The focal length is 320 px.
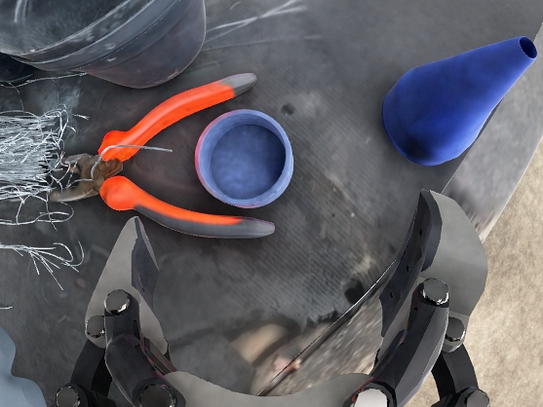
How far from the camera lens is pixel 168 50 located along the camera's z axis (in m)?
0.183

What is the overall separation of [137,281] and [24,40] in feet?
0.557

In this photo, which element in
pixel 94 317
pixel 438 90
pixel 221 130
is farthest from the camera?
pixel 221 130

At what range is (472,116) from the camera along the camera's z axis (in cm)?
15.2

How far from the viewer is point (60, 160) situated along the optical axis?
214 millimetres

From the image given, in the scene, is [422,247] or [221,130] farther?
[221,130]

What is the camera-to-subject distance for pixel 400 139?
21.1cm

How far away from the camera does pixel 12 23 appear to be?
0.134 metres

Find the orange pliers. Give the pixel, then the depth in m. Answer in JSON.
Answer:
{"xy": [111, 161], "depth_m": 0.221}

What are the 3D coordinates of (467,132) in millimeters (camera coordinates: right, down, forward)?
(119, -43, 166)

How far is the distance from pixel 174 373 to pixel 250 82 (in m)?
0.203

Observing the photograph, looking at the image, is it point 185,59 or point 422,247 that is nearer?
point 422,247

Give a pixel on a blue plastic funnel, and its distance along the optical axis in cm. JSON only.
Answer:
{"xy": [459, 98], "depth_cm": 14.8}

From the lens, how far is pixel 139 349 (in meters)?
0.064

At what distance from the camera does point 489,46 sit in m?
0.119

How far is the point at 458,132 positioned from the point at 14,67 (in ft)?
1.223

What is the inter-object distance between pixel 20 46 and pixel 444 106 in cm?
25.5

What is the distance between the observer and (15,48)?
0.128m

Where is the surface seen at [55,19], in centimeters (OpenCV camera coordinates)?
(-16.0, -13.7, 17.0)
